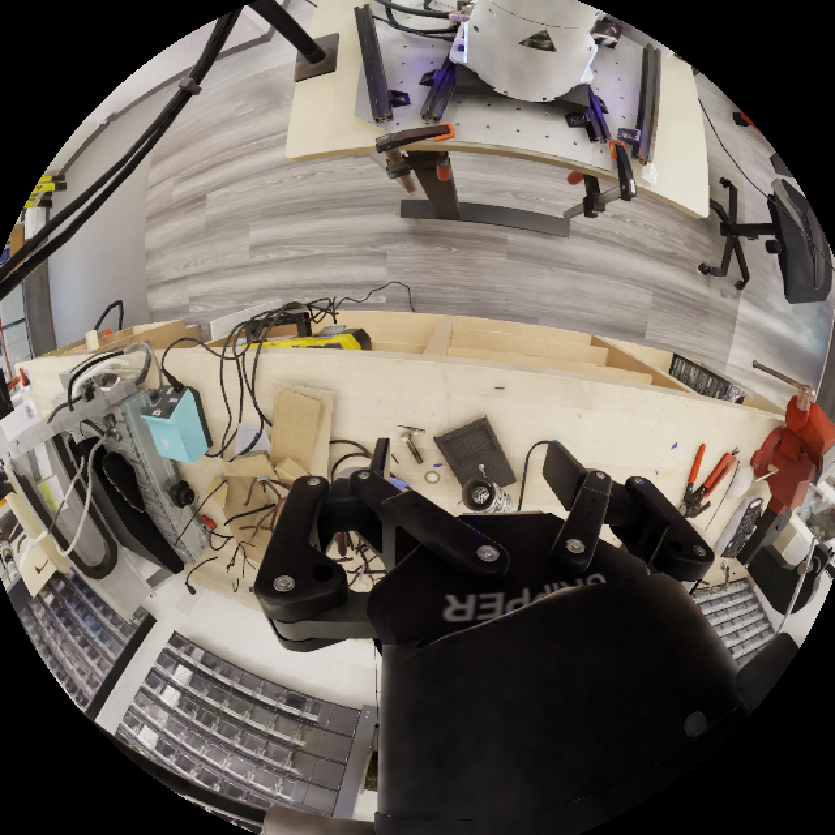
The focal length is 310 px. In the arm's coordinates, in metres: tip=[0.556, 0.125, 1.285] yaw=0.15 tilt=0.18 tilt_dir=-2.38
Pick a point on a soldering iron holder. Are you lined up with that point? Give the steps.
Soldering iron holder: at (483, 465)
Spot straight below the gripper: (463, 300)
Error right in the picture ~ 0.045 m
Error up in the picture ~ -0.169 m
Picture right, in the arm's axes = (cos(yaw), sin(yaw)) = (cos(0.15), sin(0.15)) = (0.989, 0.149)
Picture up, in the arm's axes = (-sin(yaw), cos(yaw)) = (-0.149, 0.989)
Move = error right * picture right + error up * picture up = 0.045 * (0.989, 0.149) + (-0.169) * (-0.149, 0.989) = (0.070, -0.160) m
Goal = tip + move = (0.556, 0.125) + (0.070, -0.160) = (0.626, -0.035) m
Length of the move = sqrt(0.070**2 + (-0.160)**2) = 0.175 m
Lined up (within 0.02 m)? 0.175 >= 0.02, so no
